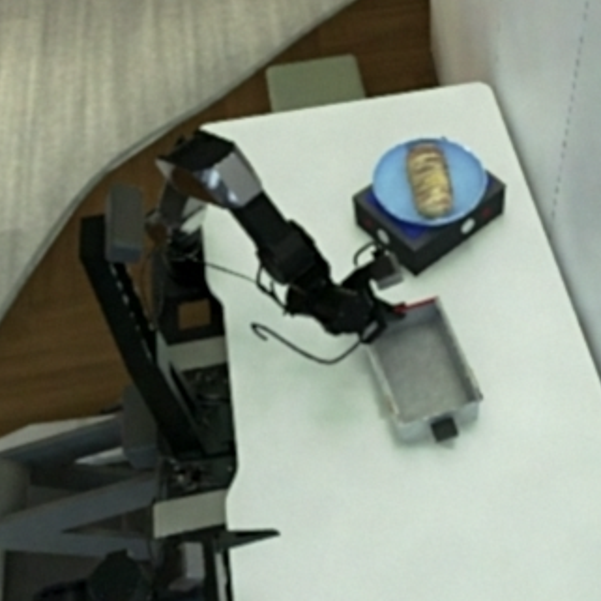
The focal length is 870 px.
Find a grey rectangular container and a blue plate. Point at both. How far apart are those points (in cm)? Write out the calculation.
Grey rectangular container: at (448, 386), depth ≈ 136.4 cm
Blue plate: at (390, 188), depth ≈ 149.8 cm
Gap across the image ≈ 34.4 cm
Depth gap = 149.8 − 136.4 = 13.4 cm
Distance = √(gap across the image² + depth gap²) = √(34.4² + 13.4²) = 36.9 cm
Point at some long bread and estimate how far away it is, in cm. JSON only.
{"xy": [425, 165], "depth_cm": 147.4}
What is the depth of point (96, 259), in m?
1.001
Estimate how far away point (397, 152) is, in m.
1.531
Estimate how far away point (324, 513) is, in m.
1.255
